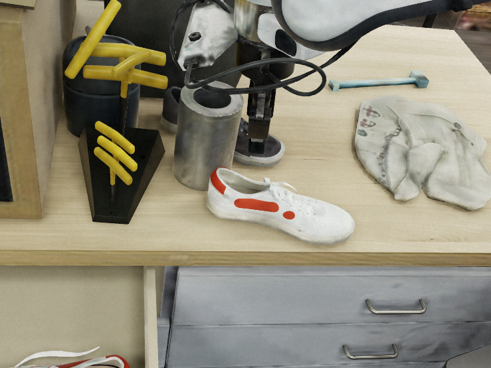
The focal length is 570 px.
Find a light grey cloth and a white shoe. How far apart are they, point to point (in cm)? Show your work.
Light grey cloth: at (384, 136), depth ≈ 112.9 cm
White shoe: at (309, 212), depth ≈ 89.5 cm
Difference across the image ≈ 23.3 cm
Depth difference = 112.9 - 89.5 = 23.4 cm
Distance = √(difference across the image² + depth difference²) = √(23.3² + 23.4²) = 33.0 cm
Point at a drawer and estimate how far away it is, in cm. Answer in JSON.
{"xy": [195, 347], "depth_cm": 104.7}
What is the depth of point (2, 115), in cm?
73.3
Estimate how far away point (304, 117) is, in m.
1.170
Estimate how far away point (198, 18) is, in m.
0.696
